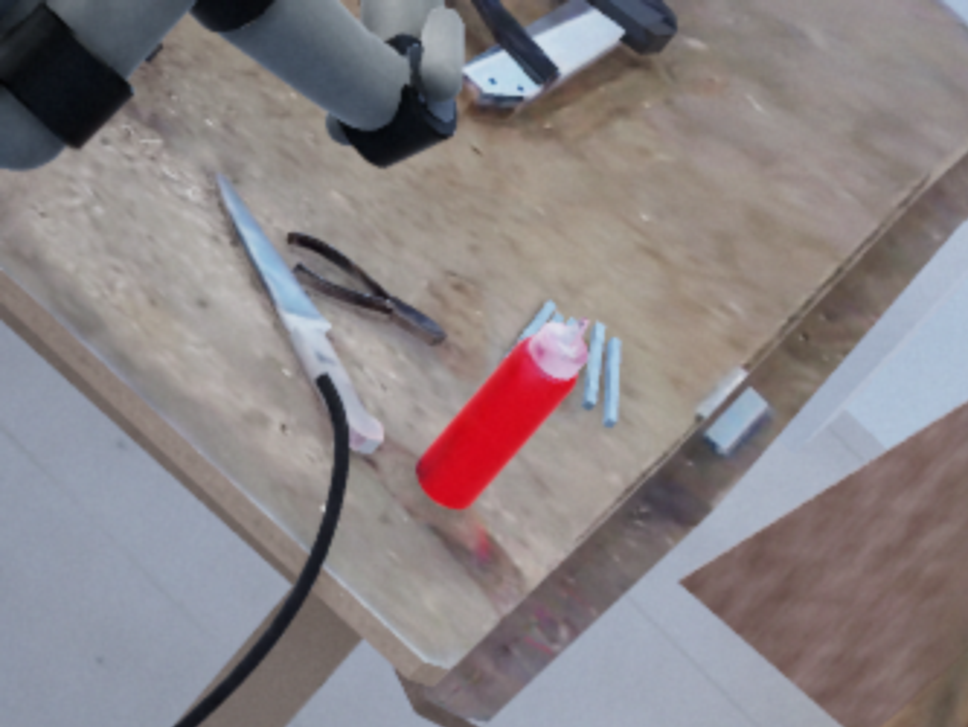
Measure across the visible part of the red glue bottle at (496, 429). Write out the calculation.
Physical size ~ 5.5 cm
Endpoints: (468, 404), (520, 450)
Size in the image = sqrt((520 - 468)**2 + (450 - 404)**2) = 69 px
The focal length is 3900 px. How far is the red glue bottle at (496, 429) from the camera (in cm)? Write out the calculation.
Depth = focal length * physical size / size in the image = 3900 * 5.5 / 69 = 310.9 cm
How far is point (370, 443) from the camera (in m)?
3.146
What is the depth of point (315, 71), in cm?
285.6
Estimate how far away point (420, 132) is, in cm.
294.1
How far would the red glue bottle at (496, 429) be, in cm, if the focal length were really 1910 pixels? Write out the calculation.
Depth = focal length * physical size / size in the image = 1910 * 5.5 / 69 = 152.2 cm
